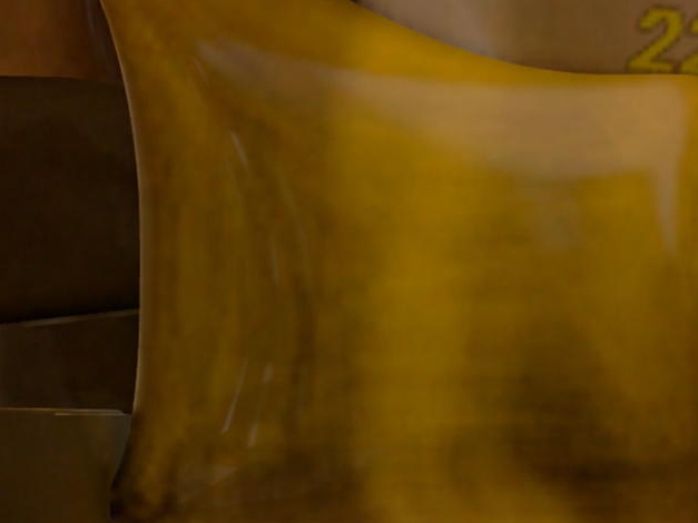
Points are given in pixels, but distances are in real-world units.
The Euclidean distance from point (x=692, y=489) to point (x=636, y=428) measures 1 cm.
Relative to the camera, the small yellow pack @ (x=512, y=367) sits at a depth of 8 cm.
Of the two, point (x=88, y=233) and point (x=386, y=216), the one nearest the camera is point (x=386, y=216).
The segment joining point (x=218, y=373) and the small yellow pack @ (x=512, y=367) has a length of 3 cm.
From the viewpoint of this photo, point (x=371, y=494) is 9 cm away.
